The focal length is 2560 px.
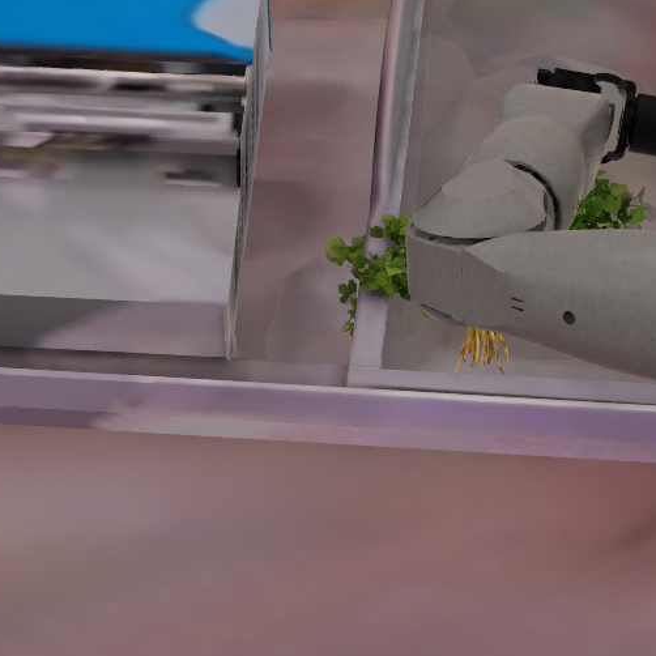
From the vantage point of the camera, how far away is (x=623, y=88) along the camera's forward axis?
2445 millimetres

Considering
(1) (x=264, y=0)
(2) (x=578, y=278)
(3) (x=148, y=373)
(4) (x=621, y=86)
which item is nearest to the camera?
(2) (x=578, y=278)

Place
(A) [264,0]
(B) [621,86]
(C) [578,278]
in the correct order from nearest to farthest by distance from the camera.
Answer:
(C) [578,278]
(B) [621,86]
(A) [264,0]

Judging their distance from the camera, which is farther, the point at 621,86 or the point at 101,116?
the point at 101,116

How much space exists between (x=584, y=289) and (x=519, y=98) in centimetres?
45.7

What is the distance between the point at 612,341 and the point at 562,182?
29.7cm

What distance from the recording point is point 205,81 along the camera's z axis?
103.81 inches

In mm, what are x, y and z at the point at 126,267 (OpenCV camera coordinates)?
(-203, -61, 2573)

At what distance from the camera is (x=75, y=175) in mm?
2640

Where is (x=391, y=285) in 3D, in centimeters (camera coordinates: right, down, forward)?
(6.5, -4.4, 262.9)

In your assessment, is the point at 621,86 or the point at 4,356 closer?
the point at 621,86

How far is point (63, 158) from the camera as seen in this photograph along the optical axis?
265.0 cm

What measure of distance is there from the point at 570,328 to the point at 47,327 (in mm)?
816

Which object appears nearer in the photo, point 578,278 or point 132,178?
point 578,278

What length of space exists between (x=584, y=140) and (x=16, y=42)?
68.6 centimetres

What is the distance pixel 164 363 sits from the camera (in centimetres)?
261.8

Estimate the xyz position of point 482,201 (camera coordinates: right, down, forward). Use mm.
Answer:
(122, -99, 2017)

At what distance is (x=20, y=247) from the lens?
8.498 feet

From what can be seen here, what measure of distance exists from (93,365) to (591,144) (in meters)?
0.600

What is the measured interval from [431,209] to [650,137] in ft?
1.505

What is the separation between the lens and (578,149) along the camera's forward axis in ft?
7.402

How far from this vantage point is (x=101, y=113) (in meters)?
2.622

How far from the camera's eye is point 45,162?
2648 millimetres
